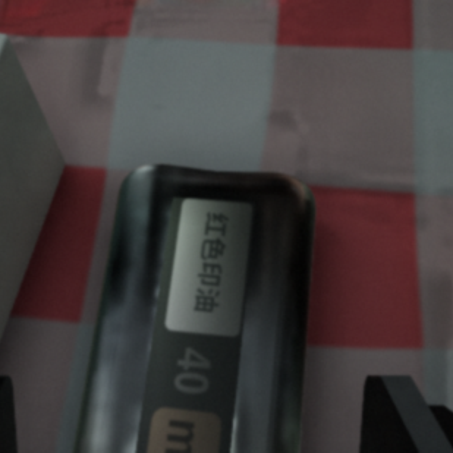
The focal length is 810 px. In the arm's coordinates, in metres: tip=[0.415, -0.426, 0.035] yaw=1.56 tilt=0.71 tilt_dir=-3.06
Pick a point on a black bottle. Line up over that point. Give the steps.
Black bottle: at (164, 308)
Going straight down, the gripper lands at: (195, 444)
Offset right in the image ~ -0.006 m
Offset up in the image ~ 0.027 m
Image right, in the arm's axes = (cos(yaw), sin(yaw)) = (cos(1.56), sin(1.56)) = (0.011, 1.000)
Image up, in the arm's axes = (-sin(yaw), cos(yaw)) = (-1.000, 0.011)
Move = offset right * image right + offset up * image up = -0.006 * (0.011, 1.000) + 0.027 * (-1.000, 0.011) = (-0.027, -0.006) m
Goal = tip + move = (0.415, -0.426) + (-0.027, -0.006) = (0.388, -0.432) m
Distance to move = sqrt((-0.027)**2 + (-0.006)**2) = 0.028 m
Lined up before the move (within 0.02 m)? 0.028 >= 0.02, so no
